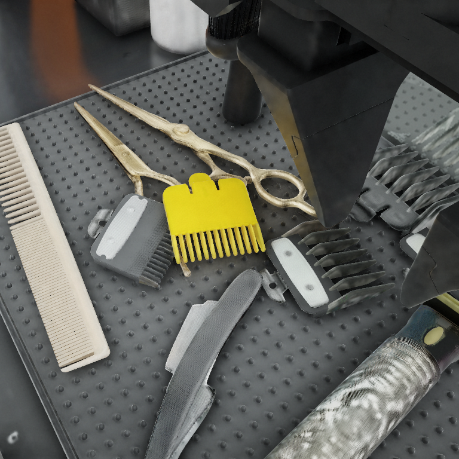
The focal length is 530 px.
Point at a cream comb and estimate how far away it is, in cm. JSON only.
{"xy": [52, 249], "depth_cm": 28.3}
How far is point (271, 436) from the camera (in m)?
0.223
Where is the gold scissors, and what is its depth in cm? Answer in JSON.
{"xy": [174, 133], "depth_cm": 33.4}
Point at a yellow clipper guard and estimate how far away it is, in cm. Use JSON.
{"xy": [184, 212], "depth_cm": 28.1}
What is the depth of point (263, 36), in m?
0.160
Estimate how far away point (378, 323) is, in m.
0.255
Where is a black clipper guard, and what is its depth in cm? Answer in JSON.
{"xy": [311, 298], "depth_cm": 25.4}
